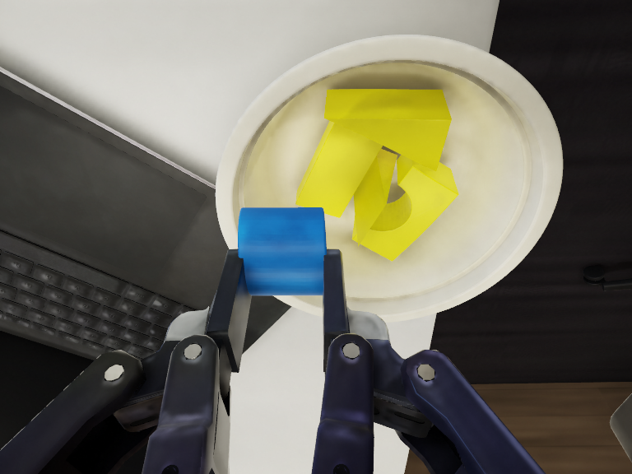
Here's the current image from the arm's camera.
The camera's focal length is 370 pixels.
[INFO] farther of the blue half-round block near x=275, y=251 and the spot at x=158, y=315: the spot at x=158, y=315
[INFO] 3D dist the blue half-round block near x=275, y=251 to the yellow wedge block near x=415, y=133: 9.3 centimetres
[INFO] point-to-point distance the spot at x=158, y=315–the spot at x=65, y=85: 17.3 centimetres
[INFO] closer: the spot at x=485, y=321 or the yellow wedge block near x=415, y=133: the yellow wedge block near x=415, y=133
